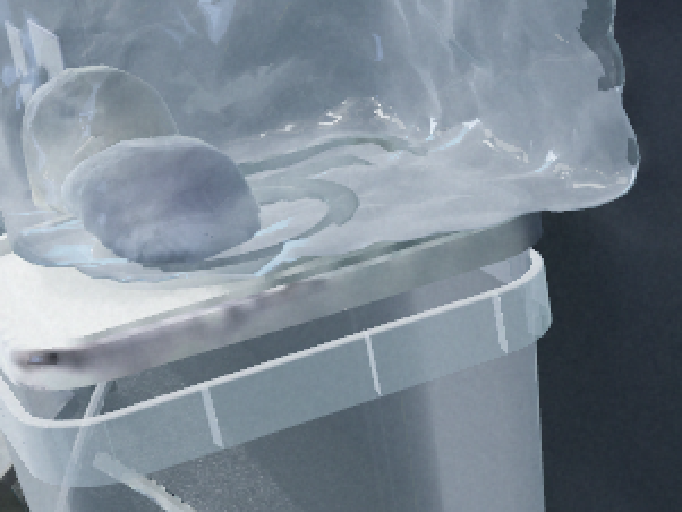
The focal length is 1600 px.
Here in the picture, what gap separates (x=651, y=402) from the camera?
668 mm

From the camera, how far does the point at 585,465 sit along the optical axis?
74.0 centimetres

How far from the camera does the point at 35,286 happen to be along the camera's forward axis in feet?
2.241

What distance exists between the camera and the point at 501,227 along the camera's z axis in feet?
2.118

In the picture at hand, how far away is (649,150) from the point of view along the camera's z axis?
61.7 cm

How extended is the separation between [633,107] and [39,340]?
0.248 m

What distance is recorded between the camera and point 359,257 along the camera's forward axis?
2.128 ft

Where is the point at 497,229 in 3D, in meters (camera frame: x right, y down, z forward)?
(0.062, -0.010, 0.644)

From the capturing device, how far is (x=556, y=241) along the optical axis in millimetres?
707

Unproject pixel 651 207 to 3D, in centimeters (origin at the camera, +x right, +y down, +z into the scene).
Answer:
(11.9, -1.9, 62.6)

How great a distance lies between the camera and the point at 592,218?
2.203 feet

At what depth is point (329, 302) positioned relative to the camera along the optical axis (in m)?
0.621

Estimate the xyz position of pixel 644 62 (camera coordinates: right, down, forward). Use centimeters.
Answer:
(11.2, -7.2, 60.3)
